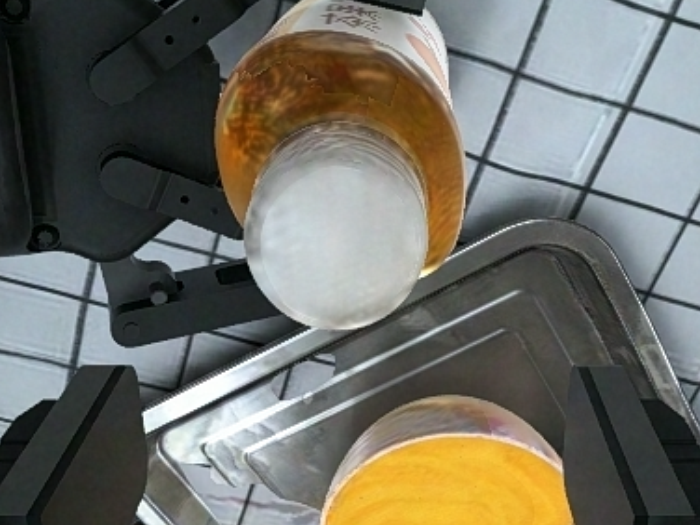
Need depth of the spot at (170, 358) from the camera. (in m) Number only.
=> 0.421
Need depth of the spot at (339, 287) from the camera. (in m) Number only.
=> 0.187
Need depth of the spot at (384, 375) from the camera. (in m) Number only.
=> 0.422
